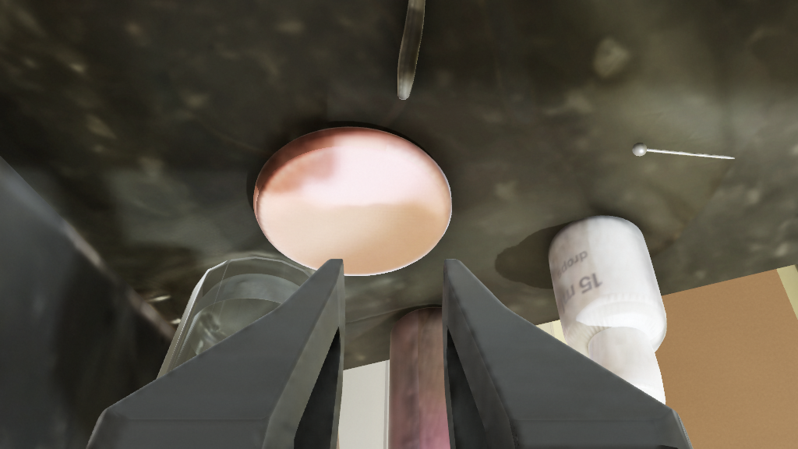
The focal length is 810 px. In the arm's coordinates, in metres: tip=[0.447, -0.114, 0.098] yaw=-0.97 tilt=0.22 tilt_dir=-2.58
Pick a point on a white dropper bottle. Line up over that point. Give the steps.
White dropper bottle: pixel (620, 278)
Spot straight below the gripper: (397, 81)
Gap right in the image ≈ 0.064 m
Gap up in the image ≈ -0.051 m
Image right, in the arm's axes = (cos(yaw), sin(yaw)) = (cos(-0.97), sin(-0.97)) = (0.565, -0.825)
Image up, in the arm's axes = (-sin(yaw), cos(yaw)) = (0.825, 0.565)
Move = gap right * image right + gap up * image up = 0.064 * (0.565, -0.825) + (-0.051) * (0.825, 0.565) = (-0.006, -0.082) m
Target = tip + move = (0.447, -0.114) + (-0.006, -0.082) = (0.441, -0.196) m
Distance to move = sqrt((-0.006)^2 + (-0.082)^2) = 0.082 m
Lined up already (within 0.02 m)? 0.082 >= 0.02, so no
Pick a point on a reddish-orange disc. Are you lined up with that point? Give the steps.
Reddish-orange disc: pixel (386, 205)
Spot straight below the gripper: (397, 81)
Gap right in the image ≈ -0.004 m
Gap up in the image ≈ -0.036 m
Image right, in the arm's axes = (cos(yaw), sin(yaw)) = (cos(-0.97), sin(-0.97)) = (0.565, -0.825)
Image up, in the arm's axes = (-sin(yaw), cos(yaw)) = (0.825, 0.565)
Move = gap right * image right + gap up * image up = -0.004 * (0.565, -0.825) + (-0.036) * (0.825, 0.565) = (-0.032, -0.017) m
Target = tip + move = (0.447, -0.114) + (-0.032, -0.017) = (0.415, -0.131) m
Distance to move = sqrt((-0.032)^2 + (-0.017)^2) = 0.036 m
Lined up (within 0.02 m)? 0.036 >= 0.02, so no
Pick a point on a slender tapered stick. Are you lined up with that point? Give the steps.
Slender tapered stick: pixel (411, 32)
Spot straight below the gripper: (397, 81)
Gap right in the image ≈ 0.004 m
Gap up in the image ≈ 0.016 m
Image right, in the arm's axes = (cos(yaw), sin(yaw)) = (cos(-0.97), sin(-0.97)) = (0.565, -0.825)
Image up, in the arm's axes = (-sin(yaw), cos(yaw)) = (0.825, 0.565)
Move = gap right * image right + gap up * image up = 0.004 * (0.565, -0.825) + 0.016 * (0.825, 0.565) = (0.015, 0.006) m
Target = tip + move = (0.447, -0.114) + (0.015, 0.006) = (0.462, -0.108) m
Distance to move = sqrt(0.015^2 + 0.006^2) = 0.016 m
Lined up (within 0.02 m)? 0.016 < 0.02, so yes
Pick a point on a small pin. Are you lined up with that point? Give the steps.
Small pin: pixel (640, 148)
Spot straight below the gripper: (397, 81)
Gap right in the image ≈ 0.067 m
Gap up in the image ≈ -0.022 m
Image right, in the arm's axes = (cos(yaw), sin(yaw)) = (cos(-0.97), sin(-0.97)) = (0.565, -0.825)
Image up, in the arm's axes = (-sin(yaw), cos(yaw)) = (0.825, 0.565)
Move = gap right * image right + gap up * image up = 0.067 * (0.565, -0.825) + (-0.022) * (0.825, 0.565) = (0.020, -0.068) m
Target = tip + move = (0.447, -0.114) + (0.020, -0.068) = (0.467, -0.182) m
Distance to move = sqrt(0.020^2 + (-0.068)^2) = 0.071 m
Lined up (within 0.02 m)? 0.071 >= 0.02, so no
